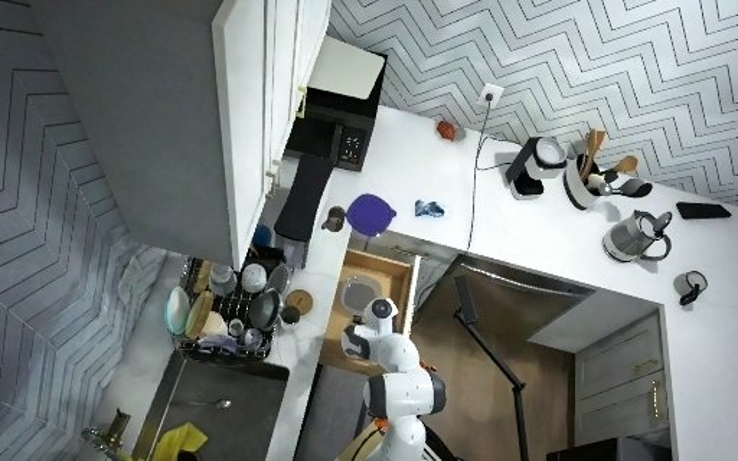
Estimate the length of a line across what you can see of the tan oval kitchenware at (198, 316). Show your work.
True size ≈ 15.6 cm
Endpoints: (191, 338), (207, 291)
Size in the image = √((207 - 191)² + (338 - 291)²) = 50 px
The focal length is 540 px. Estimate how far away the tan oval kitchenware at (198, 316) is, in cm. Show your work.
Distance = focal length · true size / size in the image = 540 · 15.6 / 50 = 168.5 cm
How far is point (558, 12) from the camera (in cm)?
192.9
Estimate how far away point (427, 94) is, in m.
2.395
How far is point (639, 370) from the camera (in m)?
2.351
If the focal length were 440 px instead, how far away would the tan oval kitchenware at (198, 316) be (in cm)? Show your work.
Distance = focal length · true size / size in the image = 440 · 15.6 / 50 = 137.3 cm
